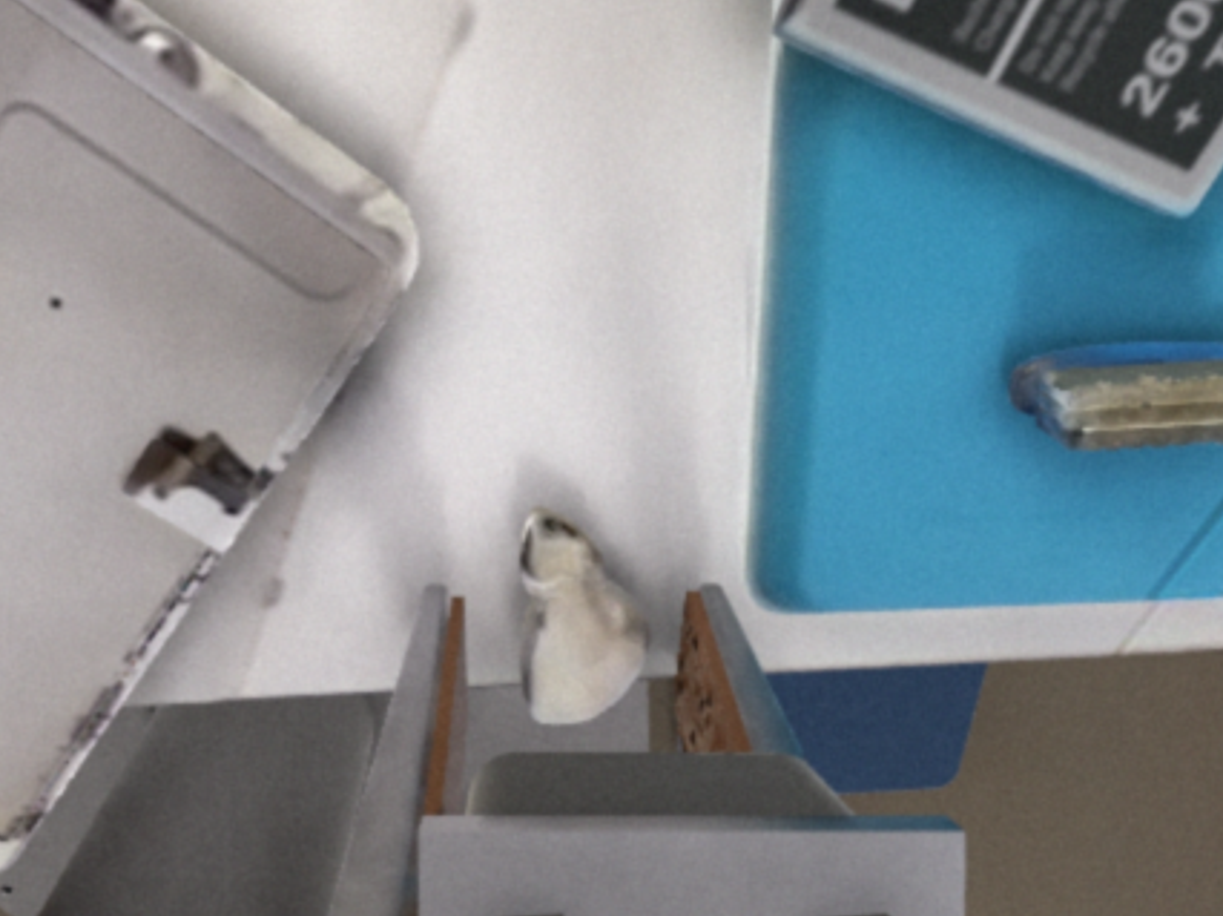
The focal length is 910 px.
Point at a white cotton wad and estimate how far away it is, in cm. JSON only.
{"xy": [567, 613], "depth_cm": 15.0}
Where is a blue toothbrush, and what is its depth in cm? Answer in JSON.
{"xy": [1080, 409], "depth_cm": 12.3}
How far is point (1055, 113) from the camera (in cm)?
11.5
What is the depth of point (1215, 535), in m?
0.148
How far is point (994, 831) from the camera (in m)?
1.230
